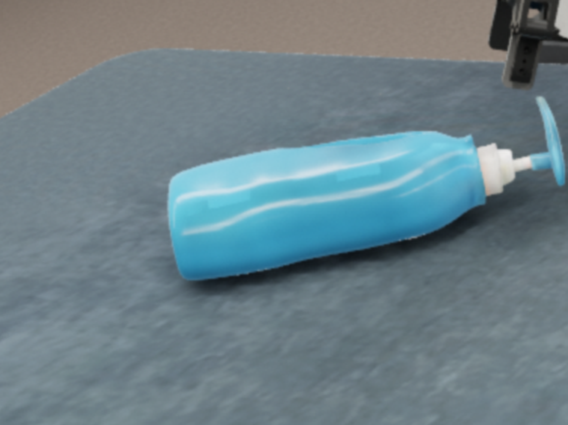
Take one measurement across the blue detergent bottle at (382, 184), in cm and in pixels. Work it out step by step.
True size ≈ 29.6 cm
Edges: (170, 230), (561, 147)
Size in pixels = √((561 − 170)² + (230 − 147)²) = 400 px
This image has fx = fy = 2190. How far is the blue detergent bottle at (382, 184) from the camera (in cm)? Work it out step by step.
Distance from the camera = focal length × true size / size in pixels = 2190 × 29.6 / 400 = 162.1 cm
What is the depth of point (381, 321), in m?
1.52
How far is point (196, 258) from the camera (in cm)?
160.9
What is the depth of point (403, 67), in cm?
200.3
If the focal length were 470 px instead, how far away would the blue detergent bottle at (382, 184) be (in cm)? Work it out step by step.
Distance from the camera = focal length × true size / size in pixels = 470 × 29.6 / 400 = 34.8 cm
